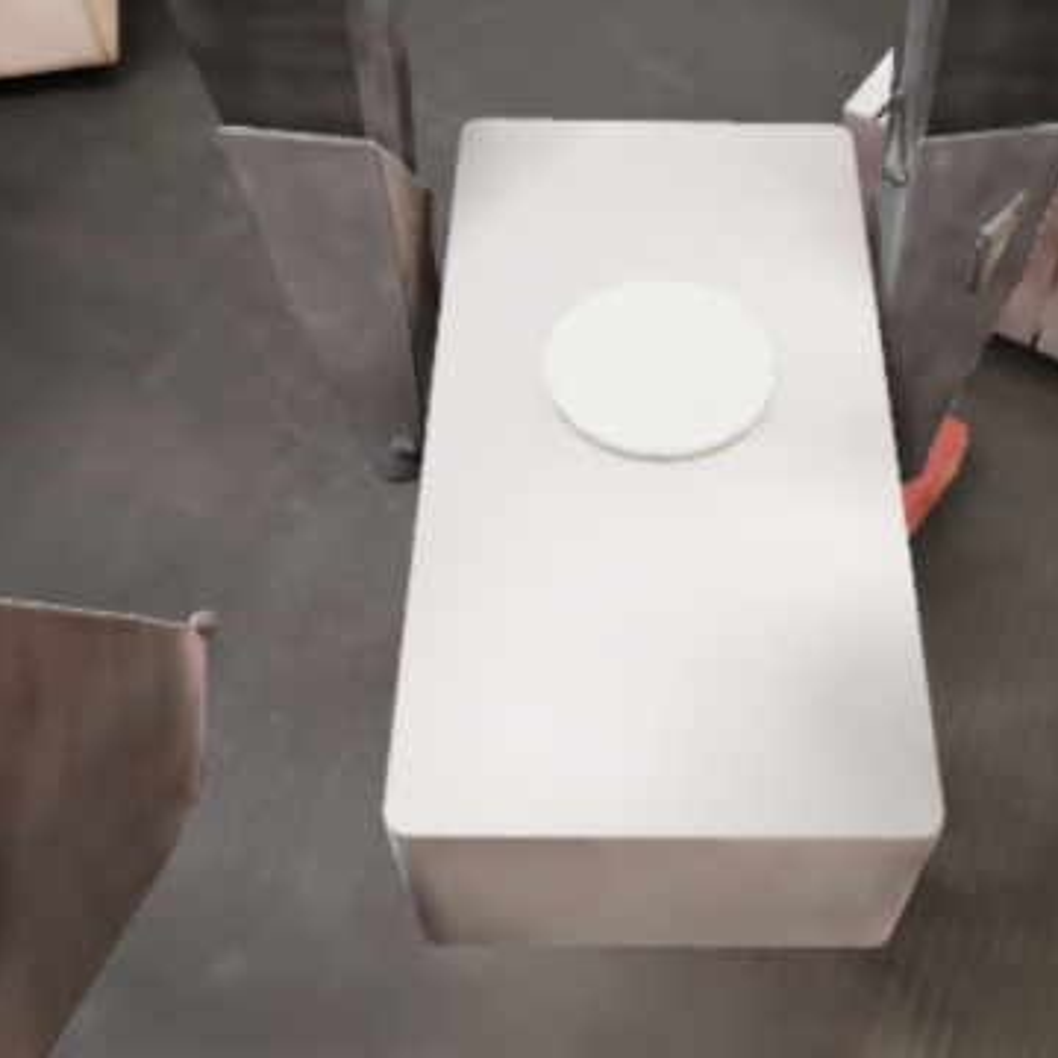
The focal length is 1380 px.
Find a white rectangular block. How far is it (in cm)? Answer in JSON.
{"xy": [756, 653], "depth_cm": 9.3}
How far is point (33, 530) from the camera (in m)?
0.231
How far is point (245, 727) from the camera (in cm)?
21.0
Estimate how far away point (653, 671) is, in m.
0.092
